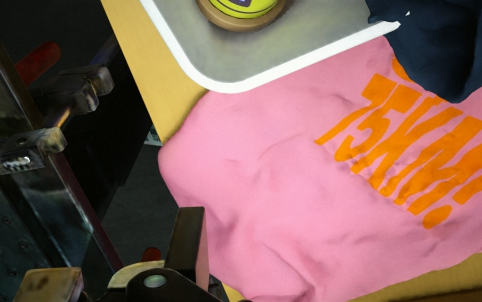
What is the projected distance from the fingertips to the spot at 472,200 along the approach direction? Use cm. Roughly is fine.
30cm.
To get my fingers lined up with the spot at 446,277, which way and how far do I move sideways? Use cm. Roughly is fine.
Right: 16cm.
How far must the end effector travel sideways and vertically to aim directly at the spot at 390,231? Use cm. Roughly is fine.
Right: 10cm; down: 16cm.
If the end effector travels 80cm straight along where it's pointed, does it stop short of the spot at 446,277? Return a boolean.
False
What forward distance along the approach axis separates the fingertips from the spot at 390,231? Use cm. Roughly is fine.
31cm.
In this wrist-cam shot, is the spot at 472,200 right of the fingers? Return a boolean.
True
